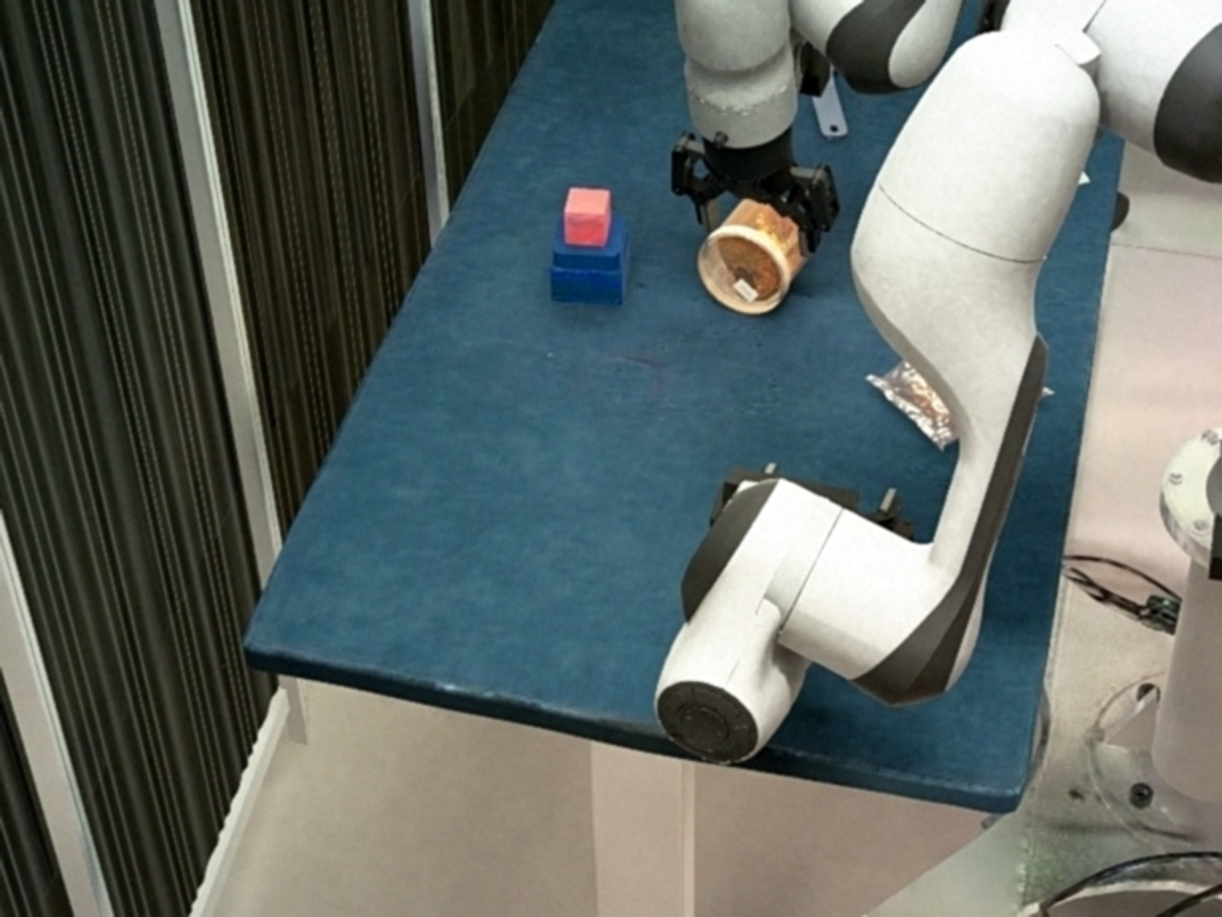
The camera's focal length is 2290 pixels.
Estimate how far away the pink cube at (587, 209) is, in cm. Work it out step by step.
Real span ≈ 4.9 cm
Endpoints: (585, 245), (589, 189)
Span in the image = √((589 - 585)² + (245 - 189)²) = 56 px
Depth = focal length × real span / span in the image = 2290 × 4.9 / 56 = 200.4 cm
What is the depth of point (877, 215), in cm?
134.1
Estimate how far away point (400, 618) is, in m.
1.776
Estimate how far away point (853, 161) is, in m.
2.202
